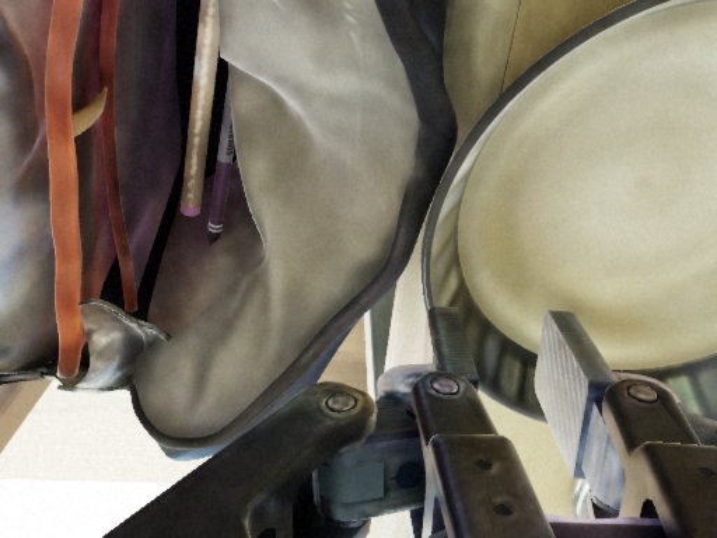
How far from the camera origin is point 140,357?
341 mm

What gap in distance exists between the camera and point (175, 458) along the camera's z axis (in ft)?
0.972

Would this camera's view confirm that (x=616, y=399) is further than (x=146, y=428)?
No

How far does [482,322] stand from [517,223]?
0.146 feet

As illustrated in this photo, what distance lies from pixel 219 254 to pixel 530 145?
0.169m

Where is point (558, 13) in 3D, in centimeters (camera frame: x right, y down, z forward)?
(7.3, -9.4, 26.1)

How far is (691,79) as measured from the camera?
0.874ft

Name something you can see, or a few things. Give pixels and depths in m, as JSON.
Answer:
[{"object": "purple pencil", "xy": [213, 223], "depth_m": 0.375}, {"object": "beige glittery pen", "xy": [206, 32], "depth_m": 0.311}]

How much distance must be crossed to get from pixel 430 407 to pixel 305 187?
18.4 centimetres

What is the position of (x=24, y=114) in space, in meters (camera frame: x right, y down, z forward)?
(-0.127, -0.059, 0.270)

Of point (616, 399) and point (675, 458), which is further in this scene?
point (616, 399)

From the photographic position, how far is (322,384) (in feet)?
0.409

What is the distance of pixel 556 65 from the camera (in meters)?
0.234

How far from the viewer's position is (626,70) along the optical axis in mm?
260

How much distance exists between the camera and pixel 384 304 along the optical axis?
2.472ft

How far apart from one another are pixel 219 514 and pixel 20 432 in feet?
5.413

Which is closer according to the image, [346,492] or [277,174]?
[346,492]

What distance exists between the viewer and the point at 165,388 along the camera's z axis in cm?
31.7
